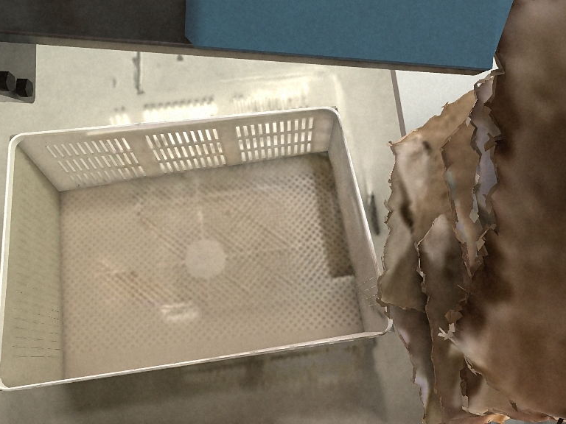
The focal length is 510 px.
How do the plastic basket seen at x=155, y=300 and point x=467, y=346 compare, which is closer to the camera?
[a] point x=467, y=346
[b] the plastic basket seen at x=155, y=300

[a]

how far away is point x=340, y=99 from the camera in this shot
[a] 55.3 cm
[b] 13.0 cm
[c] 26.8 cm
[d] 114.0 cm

[d]

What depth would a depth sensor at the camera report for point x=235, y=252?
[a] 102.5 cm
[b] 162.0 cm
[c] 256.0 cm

[a]

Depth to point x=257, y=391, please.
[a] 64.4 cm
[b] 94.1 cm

[b]

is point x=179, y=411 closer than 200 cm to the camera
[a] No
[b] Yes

[b]

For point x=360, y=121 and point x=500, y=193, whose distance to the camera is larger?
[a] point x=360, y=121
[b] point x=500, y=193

[a]

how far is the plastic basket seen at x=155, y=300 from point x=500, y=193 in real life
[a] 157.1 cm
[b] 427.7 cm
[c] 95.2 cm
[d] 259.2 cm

[c]

